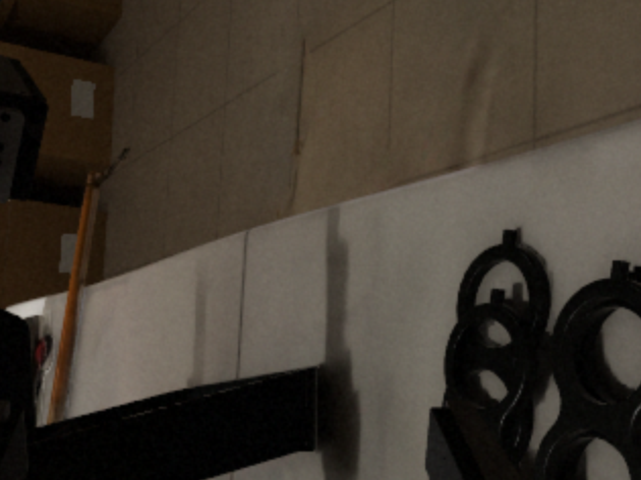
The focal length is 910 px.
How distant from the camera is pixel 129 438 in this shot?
1.688ft

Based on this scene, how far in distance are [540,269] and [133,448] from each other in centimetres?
24.5

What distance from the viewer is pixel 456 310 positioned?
0.490 metres

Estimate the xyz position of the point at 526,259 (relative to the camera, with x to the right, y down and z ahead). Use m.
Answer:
(0.098, 0.010, 0.452)

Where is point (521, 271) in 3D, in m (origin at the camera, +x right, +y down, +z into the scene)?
(0.096, 0.016, 0.453)

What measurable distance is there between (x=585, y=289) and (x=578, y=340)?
0.026 meters

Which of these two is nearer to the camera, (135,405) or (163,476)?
(163,476)

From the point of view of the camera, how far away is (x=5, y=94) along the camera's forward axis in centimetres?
35.7

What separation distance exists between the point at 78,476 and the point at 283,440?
0.440 ft

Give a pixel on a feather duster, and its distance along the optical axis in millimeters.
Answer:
(74, 291), 1075 millimeters

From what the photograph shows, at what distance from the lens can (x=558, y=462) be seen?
41.2 centimetres

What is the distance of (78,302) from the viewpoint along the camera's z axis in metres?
1.078

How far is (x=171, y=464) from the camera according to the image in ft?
1.722

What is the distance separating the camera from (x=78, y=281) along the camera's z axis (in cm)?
107.6

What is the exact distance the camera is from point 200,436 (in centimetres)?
53.8

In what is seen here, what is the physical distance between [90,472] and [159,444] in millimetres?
45
